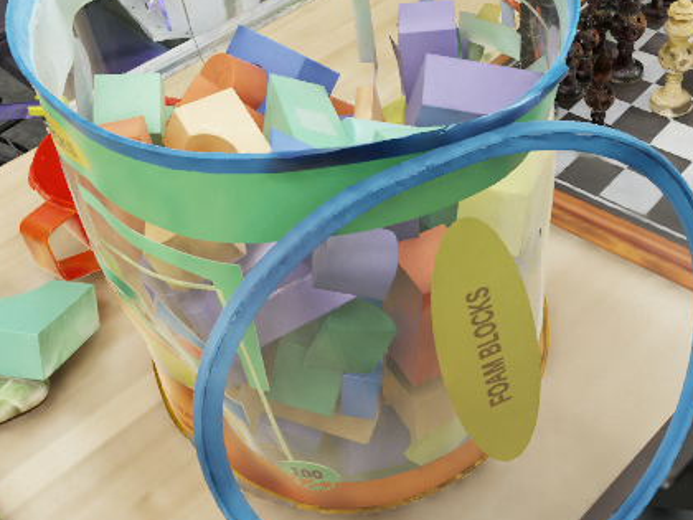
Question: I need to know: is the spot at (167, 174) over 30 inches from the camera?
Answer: no

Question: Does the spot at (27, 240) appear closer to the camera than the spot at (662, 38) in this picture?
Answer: yes

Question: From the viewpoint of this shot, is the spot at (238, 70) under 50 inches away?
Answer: yes

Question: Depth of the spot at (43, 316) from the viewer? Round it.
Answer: Around 25 inches.

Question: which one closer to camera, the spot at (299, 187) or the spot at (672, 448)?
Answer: The spot at (299, 187), by the look of it.

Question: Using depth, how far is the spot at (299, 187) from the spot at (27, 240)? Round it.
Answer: That's roughly 15 inches.

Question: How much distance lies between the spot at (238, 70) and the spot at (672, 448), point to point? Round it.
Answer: Somewhere around 14 inches.

